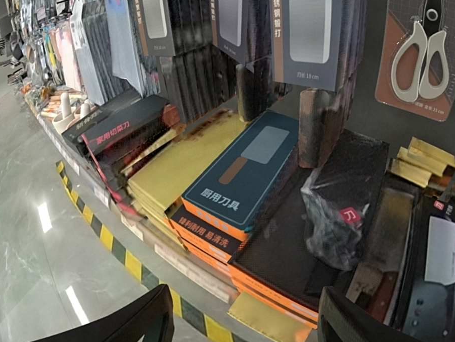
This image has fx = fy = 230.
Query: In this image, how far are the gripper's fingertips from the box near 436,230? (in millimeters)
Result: 397 mm
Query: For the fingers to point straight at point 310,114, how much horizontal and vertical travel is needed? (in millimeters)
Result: 75 mm right, then 65 mm up
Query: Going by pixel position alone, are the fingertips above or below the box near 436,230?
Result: below
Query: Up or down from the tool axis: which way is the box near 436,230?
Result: down
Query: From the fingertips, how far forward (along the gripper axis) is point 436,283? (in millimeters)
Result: 115 mm
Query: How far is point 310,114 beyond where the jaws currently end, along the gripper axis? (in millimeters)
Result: 209 mm
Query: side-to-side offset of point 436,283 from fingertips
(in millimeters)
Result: 280 mm right
